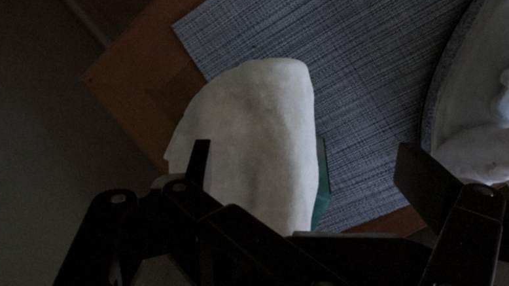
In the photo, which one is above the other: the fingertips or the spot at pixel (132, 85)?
the spot at pixel (132, 85)

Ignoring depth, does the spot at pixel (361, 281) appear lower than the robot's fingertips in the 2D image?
yes

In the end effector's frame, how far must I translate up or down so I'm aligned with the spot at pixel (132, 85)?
45 mm down

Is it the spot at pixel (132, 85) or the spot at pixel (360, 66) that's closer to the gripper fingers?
the spot at pixel (360, 66)

